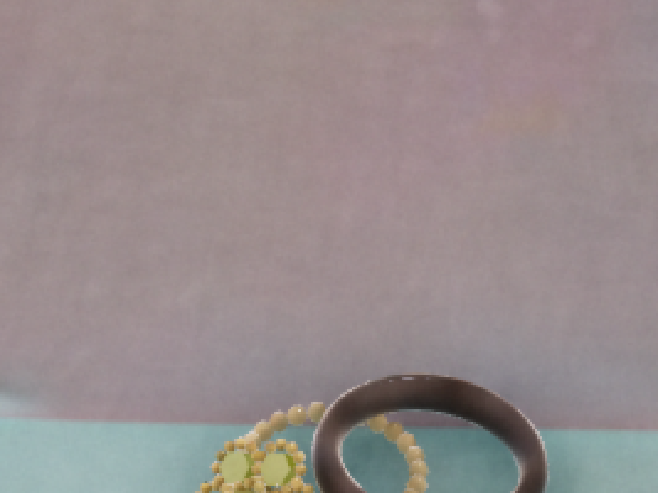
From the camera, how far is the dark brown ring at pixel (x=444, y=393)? approx. 22.9 in
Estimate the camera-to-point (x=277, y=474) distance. approx. 22.5 in
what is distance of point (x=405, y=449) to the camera approx. 22.9 in
